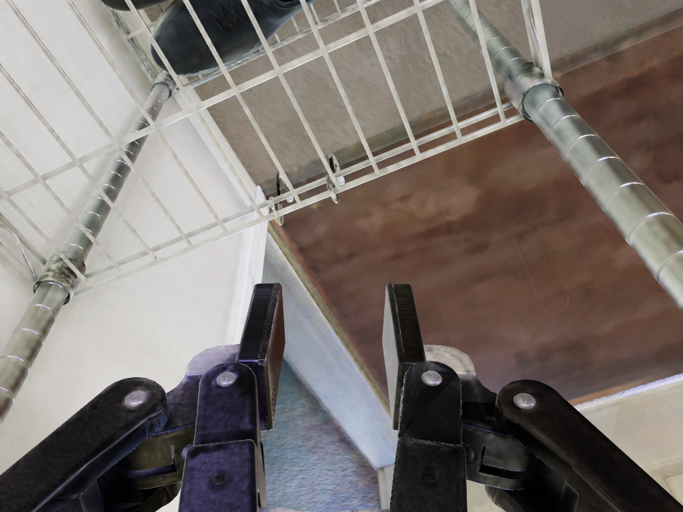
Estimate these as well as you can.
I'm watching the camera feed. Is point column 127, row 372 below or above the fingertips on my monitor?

below

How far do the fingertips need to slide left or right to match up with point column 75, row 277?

20.9 centimeters to the left

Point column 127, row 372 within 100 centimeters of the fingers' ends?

yep

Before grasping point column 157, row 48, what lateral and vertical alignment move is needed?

10.6 centimeters to the left / 4.6 centimeters up

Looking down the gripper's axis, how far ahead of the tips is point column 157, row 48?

20.7 centimeters

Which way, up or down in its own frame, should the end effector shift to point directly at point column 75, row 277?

down

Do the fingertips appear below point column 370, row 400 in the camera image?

nope

